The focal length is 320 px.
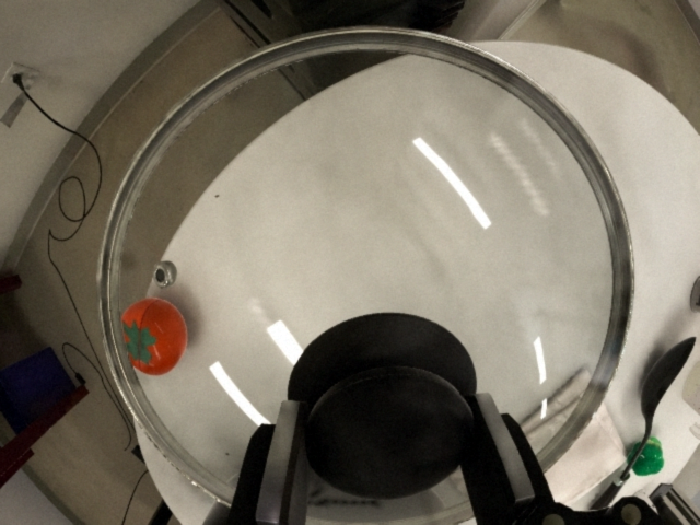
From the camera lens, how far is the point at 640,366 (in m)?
0.236

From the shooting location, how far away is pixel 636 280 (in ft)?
0.718

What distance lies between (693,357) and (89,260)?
5.474 feet

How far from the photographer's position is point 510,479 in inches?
2.03

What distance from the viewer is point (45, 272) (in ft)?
3.283

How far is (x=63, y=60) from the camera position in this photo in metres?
0.520

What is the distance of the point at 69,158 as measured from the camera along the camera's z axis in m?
0.877

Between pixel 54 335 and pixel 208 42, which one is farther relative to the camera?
pixel 54 335

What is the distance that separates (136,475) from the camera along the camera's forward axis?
3.952ft

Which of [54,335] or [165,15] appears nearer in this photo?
[165,15]

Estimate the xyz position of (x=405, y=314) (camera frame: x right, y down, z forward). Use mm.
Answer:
(15, 14, 88)

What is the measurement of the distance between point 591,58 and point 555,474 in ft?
1.381

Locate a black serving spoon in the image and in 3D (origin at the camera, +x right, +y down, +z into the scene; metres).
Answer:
(669, 359), at (0.320, 0.097, 0.198)

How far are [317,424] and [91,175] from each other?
53.15 inches

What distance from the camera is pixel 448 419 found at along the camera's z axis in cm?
6.6

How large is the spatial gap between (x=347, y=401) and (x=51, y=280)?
1.633 m

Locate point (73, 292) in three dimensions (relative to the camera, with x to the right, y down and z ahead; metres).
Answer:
(-1.172, 0.128, 1.012)

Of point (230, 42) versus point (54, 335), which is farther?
point (54, 335)
